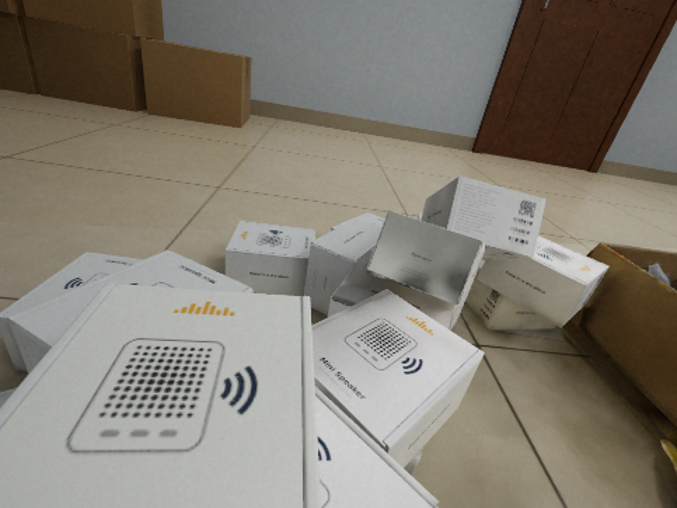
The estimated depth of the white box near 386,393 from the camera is 11.1 inches.
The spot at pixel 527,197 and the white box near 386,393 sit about 14.4 inches from each other.
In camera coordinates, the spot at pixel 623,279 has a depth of 23.2 inches.
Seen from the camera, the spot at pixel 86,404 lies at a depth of 5.8 inches.
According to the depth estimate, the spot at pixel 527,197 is 19.1 inches from the camera.
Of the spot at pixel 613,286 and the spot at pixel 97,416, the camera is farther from the spot at pixel 613,286.
